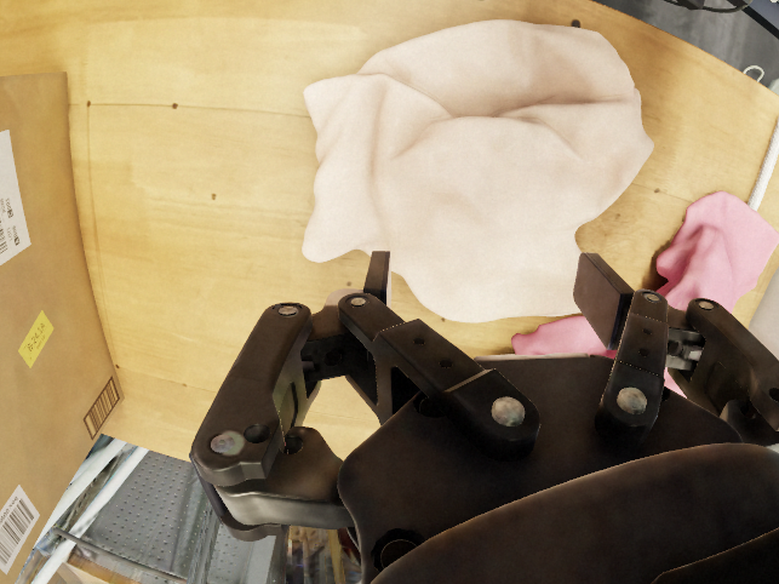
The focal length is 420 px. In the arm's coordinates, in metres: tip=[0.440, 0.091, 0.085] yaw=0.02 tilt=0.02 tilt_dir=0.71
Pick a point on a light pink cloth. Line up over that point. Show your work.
Light pink cloth: pixel (417, 167)
Where the gripper would land: (452, 195)
Offset right in the picture: about -0.024 m
Offset up in the picture: about 0.017 m
Picture right, in the arm's axes = (cos(yaw), sin(yaw)) = (cos(0.02), sin(0.02)) = (1.000, 0.020)
Picture up, in the arm's axes = (-sin(yaw), cos(yaw)) = (-0.020, 1.000)
Move = offset right * picture right + offset up * picture up = -0.024 * (1.000, 0.020) + 0.017 * (-0.020, 1.000) = (-0.024, 0.017) m
New position = tip + move = (0.440, 0.091) + (-0.024, 0.017) = (0.416, 0.108) m
Distance to move = sqrt((-0.024)^2 + 0.017^2) = 0.029 m
Lined up before moving (within 0.02 m)? 0.029 >= 0.02, so no
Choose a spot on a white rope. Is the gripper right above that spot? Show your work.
White rope: pixel (777, 133)
Where the gripper would land: (452, 195)
Offset right in the picture: about 0.351 m
Offset up in the picture: about 0.073 m
Picture right, in the arm's axes = (cos(yaw), sin(yaw)) = (cos(0.02), sin(0.02)) = (1.000, 0.020)
Picture up, in the arm's axes = (-sin(yaw), cos(yaw)) = (-0.020, 1.000)
Move = offset right * picture right + offset up * picture up = 0.351 * (1.000, 0.020) + 0.073 * (-0.020, 1.000) = (0.350, 0.080) m
New position = tip + move = (0.440, 0.091) + (0.350, 0.080) = (0.790, 0.171) m
Distance to move = sqrt(0.350^2 + 0.080^2) = 0.359 m
Lined up (within 0.02 m)? 0.359 >= 0.02, so no
